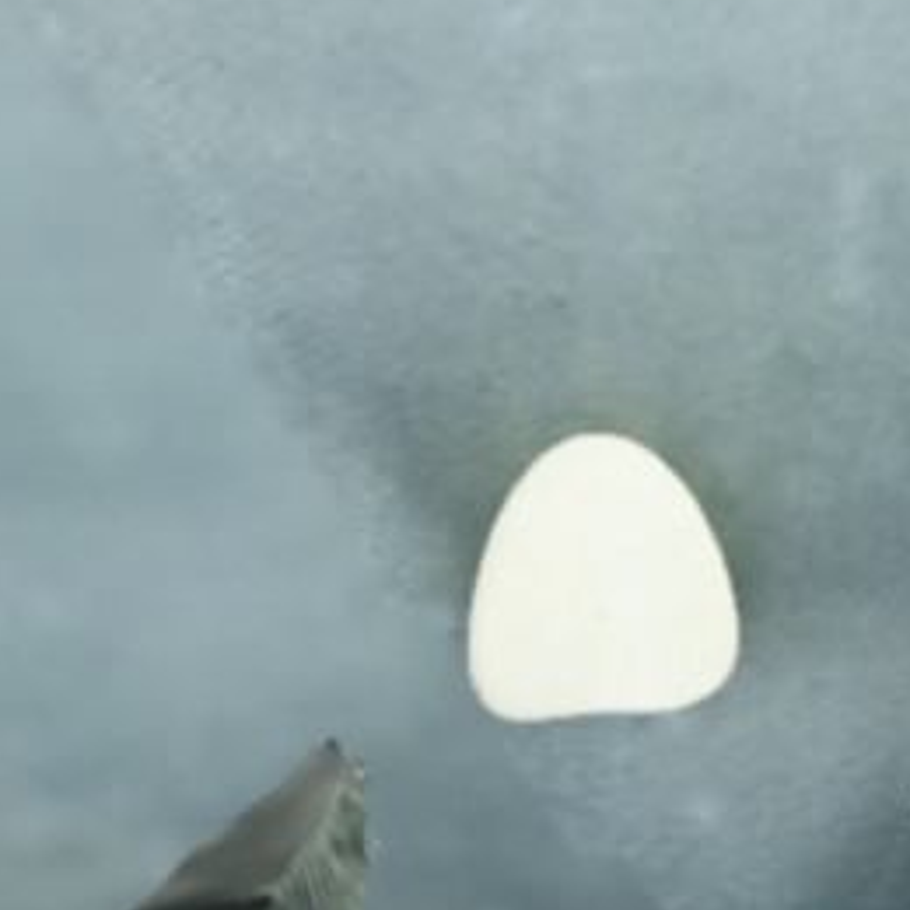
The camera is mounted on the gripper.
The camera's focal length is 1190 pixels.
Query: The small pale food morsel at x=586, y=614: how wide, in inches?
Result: 1.3
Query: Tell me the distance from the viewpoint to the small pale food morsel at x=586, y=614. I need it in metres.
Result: 0.163
